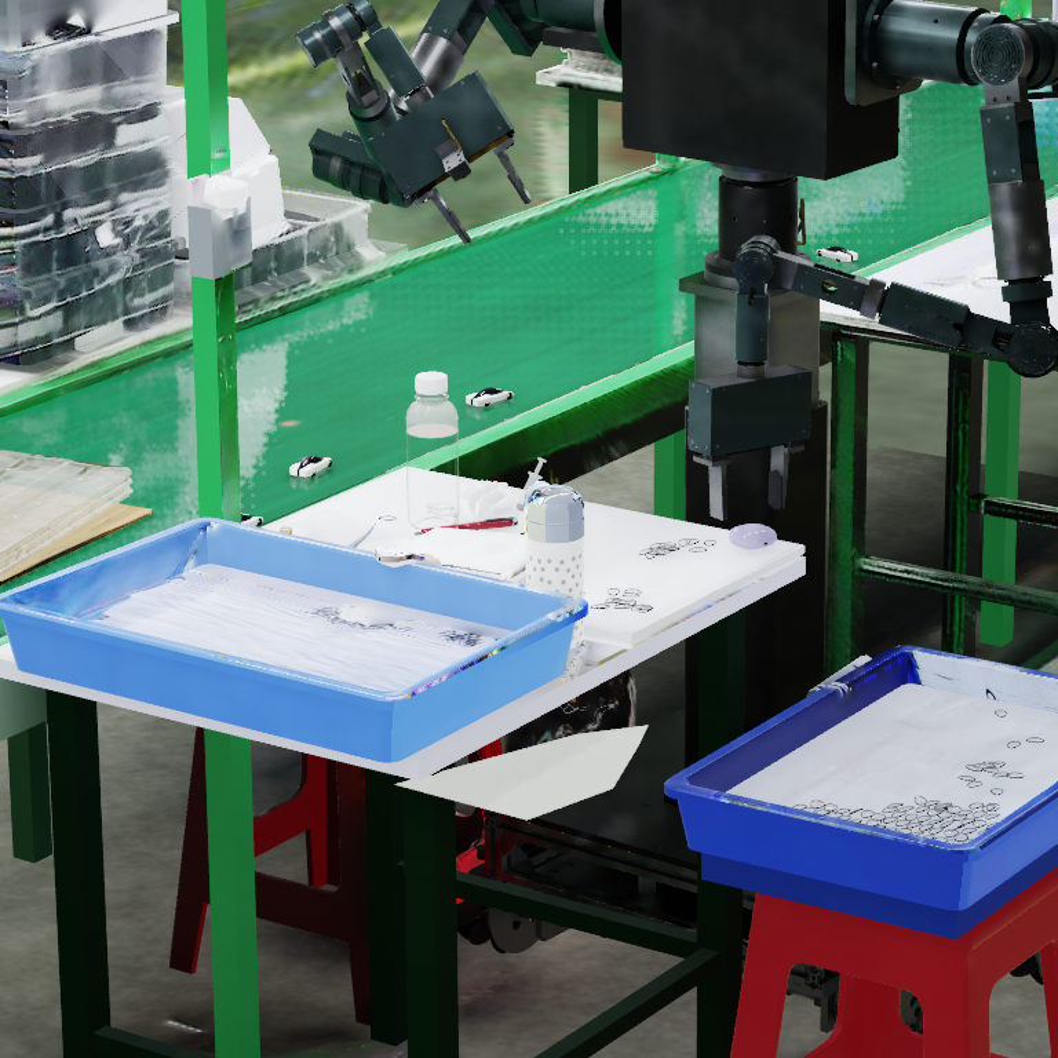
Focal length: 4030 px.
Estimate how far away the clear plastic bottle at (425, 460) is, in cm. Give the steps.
Physical size ≈ 6.3 cm
Edges: (406, 461), (458, 460)
Apparent size = √((458 − 406)² + (461 − 460)²) = 52 px
Distance = focal length × physical size ÷ apparent size = 4030 × 6.3 ÷ 52 = 488.2 cm
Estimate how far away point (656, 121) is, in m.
5.061
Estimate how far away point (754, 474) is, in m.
5.114
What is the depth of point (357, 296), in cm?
604.6
